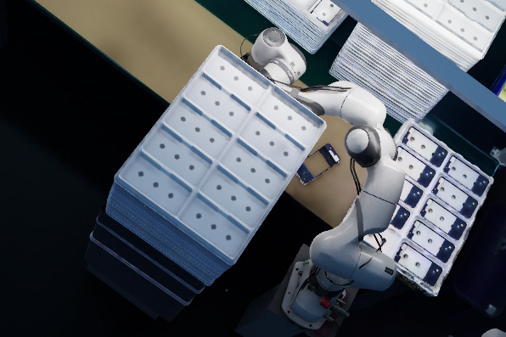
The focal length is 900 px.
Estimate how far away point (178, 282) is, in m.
2.733
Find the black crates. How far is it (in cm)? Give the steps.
Position in the image: (159, 286)
Edges: (93, 229), (184, 306)
Size in the image = √((184 − 93)² + (306 − 229)²) = 119 px
True size ≈ 39.0 cm
Distance = focal length × true size / size in the image = 900 × 39.0 / 119 = 295.0 cm
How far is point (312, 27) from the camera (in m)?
3.140
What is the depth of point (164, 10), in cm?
315.2
